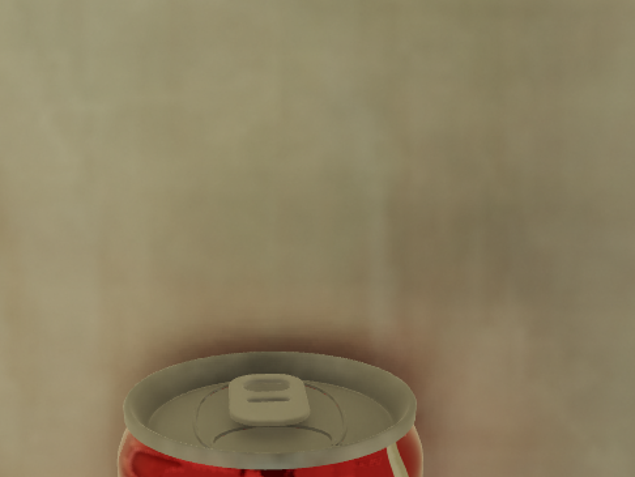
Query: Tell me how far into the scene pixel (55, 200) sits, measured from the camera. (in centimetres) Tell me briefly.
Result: Estimated at 22.0 cm.
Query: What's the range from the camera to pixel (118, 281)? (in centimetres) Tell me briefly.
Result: Close to 22.2 cm.
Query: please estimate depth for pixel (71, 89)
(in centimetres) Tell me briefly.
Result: Around 21.4 cm.
